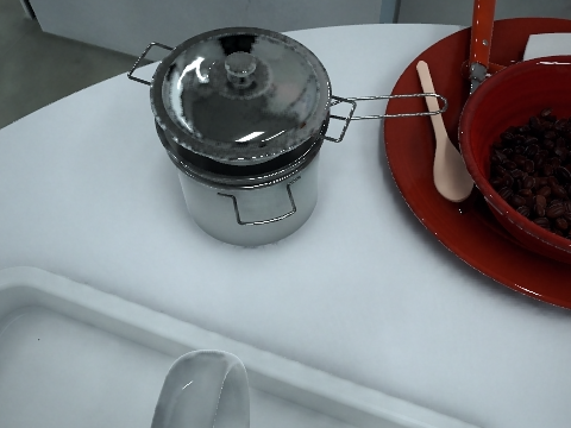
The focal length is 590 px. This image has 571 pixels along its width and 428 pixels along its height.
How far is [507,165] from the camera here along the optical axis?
374 mm

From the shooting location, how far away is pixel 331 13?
1.206m

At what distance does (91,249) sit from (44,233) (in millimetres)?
35

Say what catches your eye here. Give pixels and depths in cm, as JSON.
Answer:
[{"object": "silver stock pot", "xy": [268, 209], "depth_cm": 34.6}, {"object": "red handled utensil", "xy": [487, 17], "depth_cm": 44.0}, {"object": "wooden spoon", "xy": [450, 159], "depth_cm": 38.5}]

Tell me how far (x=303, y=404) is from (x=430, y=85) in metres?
0.243

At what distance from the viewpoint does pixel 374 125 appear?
1.429ft

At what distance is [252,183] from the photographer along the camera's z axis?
12.66 inches

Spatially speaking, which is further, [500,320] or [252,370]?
[500,320]

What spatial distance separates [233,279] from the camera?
1.203ft

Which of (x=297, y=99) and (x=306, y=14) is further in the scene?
(x=306, y=14)

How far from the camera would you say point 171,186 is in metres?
0.409

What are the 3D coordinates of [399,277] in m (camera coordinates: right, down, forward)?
(0.071, 0.040, 0.364)

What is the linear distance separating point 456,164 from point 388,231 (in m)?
0.062

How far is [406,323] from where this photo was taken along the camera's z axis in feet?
1.138

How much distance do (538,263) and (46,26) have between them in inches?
62.27

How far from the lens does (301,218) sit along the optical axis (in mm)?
375

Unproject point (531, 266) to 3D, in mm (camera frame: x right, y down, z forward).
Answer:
(146, 31, 346)

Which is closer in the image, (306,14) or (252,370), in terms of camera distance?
(252,370)
